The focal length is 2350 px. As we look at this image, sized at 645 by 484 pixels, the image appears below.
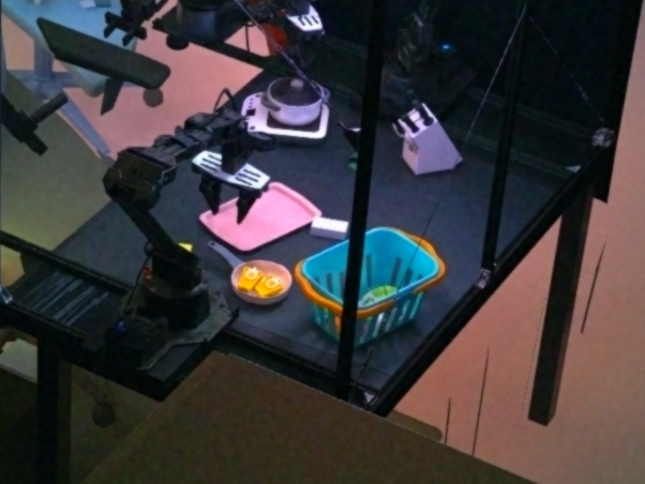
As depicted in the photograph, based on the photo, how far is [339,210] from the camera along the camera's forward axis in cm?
480.6

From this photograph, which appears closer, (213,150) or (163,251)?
(163,251)

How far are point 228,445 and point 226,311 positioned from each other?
5.921 feet

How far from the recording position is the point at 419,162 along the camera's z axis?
4.905 metres

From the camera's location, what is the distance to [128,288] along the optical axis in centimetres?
451.4

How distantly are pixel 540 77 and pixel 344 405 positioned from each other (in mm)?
2471

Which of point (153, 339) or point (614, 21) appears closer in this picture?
point (153, 339)

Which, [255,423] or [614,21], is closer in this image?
[255,423]

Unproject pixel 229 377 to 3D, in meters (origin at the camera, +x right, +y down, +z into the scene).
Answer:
(-0.108, 0.158, 2.733)

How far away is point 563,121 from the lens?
16.768ft

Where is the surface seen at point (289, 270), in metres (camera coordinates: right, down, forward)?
(-0.064, 0.056, 4.630)

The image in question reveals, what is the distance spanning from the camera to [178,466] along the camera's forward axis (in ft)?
8.539

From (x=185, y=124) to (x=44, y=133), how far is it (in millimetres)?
1133

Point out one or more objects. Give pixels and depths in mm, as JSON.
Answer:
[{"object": "white pot", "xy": [311, 115], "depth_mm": 4974}, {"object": "toy food", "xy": [254, 276], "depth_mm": 4564}]

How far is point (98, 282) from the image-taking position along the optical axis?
14.912ft

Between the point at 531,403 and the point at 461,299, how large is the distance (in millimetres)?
959

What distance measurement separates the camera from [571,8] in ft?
16.230

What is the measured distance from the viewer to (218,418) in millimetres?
2673
